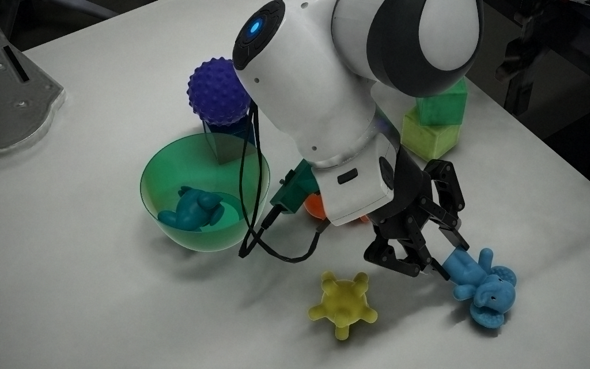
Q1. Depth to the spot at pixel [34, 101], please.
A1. Approximately 105.7 cm

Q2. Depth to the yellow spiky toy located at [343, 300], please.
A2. Approximately 78.9 cm

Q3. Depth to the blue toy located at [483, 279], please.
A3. Approximately 82.1 cm

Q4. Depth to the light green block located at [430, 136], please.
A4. Approximately 95.0 cm

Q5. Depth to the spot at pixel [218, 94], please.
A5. Approximately 90.7 cm

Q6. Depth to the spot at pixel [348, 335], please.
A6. Approximately 82.3 cm

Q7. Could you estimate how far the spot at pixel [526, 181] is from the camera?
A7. Approximately 95.6 cm

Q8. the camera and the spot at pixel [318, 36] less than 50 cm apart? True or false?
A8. False

